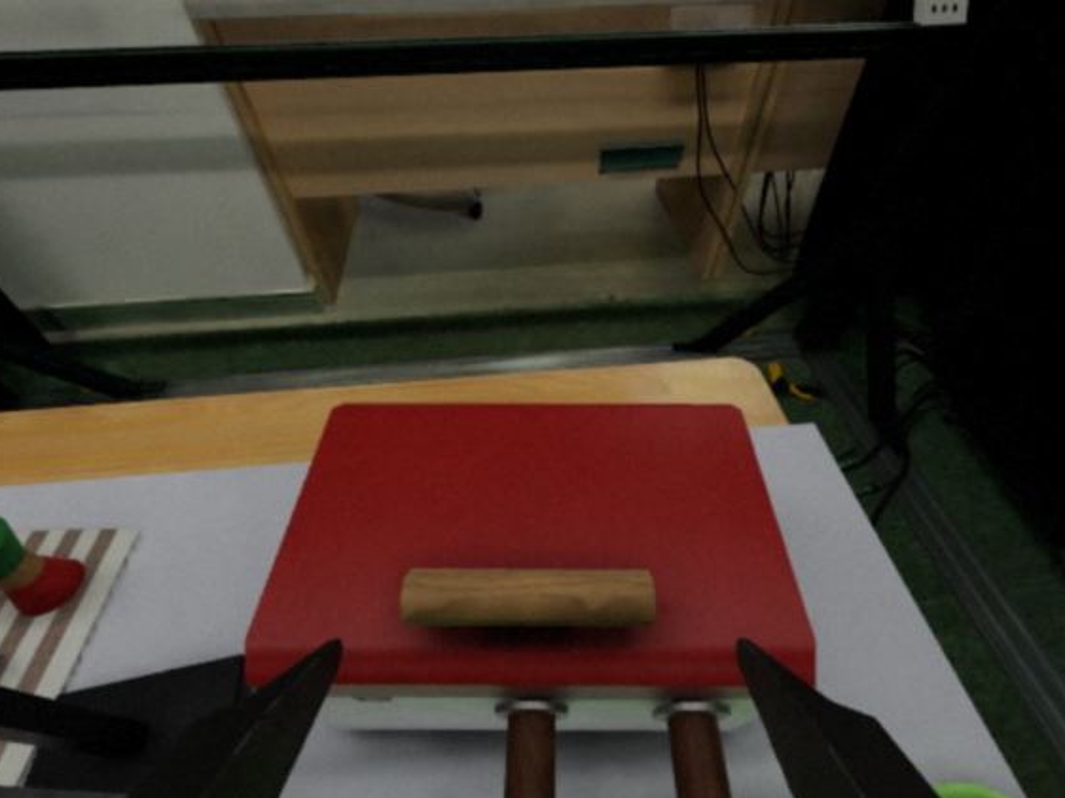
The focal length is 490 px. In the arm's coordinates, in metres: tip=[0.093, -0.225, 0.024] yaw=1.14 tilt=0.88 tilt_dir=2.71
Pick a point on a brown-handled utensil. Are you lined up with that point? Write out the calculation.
Brown-handled utensil: at (535, 715)
Going straight down, the gripper lands at: (542, 660)
Offset right in the picture ≈ -0.003 m
Offset up in the picture ≈ -0.012 m
Picture right, in the arm's axes = (cos(yaw), sin(yaw)) = (cos(1.14), sin(1.14)) = (0.418, 0.909)
Picture up, in the arm's axes = (-sin(yaw), cos(yaw)) = (-0.909, 0.418)
Move = offset right × picture right + offset up × picture up = -0.003 × (0.418, 0.909) + (-0.012) × (-0.909, 0.418) = (0.010, -0.008) m
Goal = tip + move = (0.093, -0.225) + (0.010, -0.008) = (0.103, -0.233) m
Distance to move = √(0.010² + (-0.008)²) = 0.013 m
Lined up (within 0.02 m)? 0.013 < 0.02, so yes
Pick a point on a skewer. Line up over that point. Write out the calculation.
Skewer: at (698, 778)
Going straight down, the gripper lands at: (542, 660)
Offset right in the picture ≈ 0.054 m
Offset up in the picture ≈ -0.031 m
Picture right, in the arm's axes = (cos(yaw), sin(yaw)) = (cos(1.14), sin(1.14)) = (0.418, 0.909)
Picture up, in the arm's axes = (-sin(yaw), cos(yaw)) = (-0.909, 0.418)
Move = offset right × picture right + offset up × picture up = 0.054 × (0.418, 0.909) + (-0.031) × (-0.909, 0.418) = (0.051, 0.036) m
Goal = tip + move = (0.093, -0.225) + (0.051, 0.036) = (0.144, -0.189) m
Distance to move = √(0.051² + 0.036²) = 0.062 m
Lined up before moving (within 0.02 m)? 0.062 ≥ 0.02, so no
